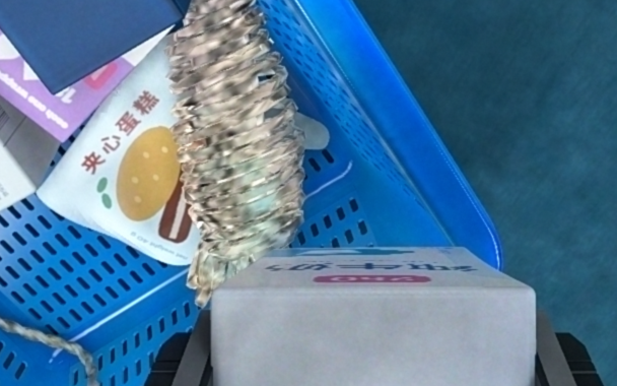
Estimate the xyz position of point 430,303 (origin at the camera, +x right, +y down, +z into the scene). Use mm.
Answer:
(23, 21, 155)

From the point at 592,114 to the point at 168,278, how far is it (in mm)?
223

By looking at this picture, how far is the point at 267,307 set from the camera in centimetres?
15.8

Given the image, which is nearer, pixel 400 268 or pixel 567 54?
pixel 400 268

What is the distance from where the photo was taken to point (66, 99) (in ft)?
1.04

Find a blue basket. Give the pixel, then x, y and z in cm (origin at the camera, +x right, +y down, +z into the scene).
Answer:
[46, 374], at (-13.0, 9.0, 41.9)

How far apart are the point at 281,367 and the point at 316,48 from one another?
14.1 cm

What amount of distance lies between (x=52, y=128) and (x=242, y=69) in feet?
0.25

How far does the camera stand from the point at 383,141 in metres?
0.28

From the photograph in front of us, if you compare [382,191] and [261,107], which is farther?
[382,191]

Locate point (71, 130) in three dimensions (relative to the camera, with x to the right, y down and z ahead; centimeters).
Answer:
(-9.2, -2.4, 32.3)

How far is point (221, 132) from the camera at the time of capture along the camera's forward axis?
0.33 metres

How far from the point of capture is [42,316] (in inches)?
16.37

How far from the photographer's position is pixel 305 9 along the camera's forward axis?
0.824ft

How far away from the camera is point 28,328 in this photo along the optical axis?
41.3 cm

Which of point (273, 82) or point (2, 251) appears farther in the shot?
point (2, 251)

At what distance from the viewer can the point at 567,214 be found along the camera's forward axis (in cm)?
41.1

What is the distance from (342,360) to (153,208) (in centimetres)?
21.6
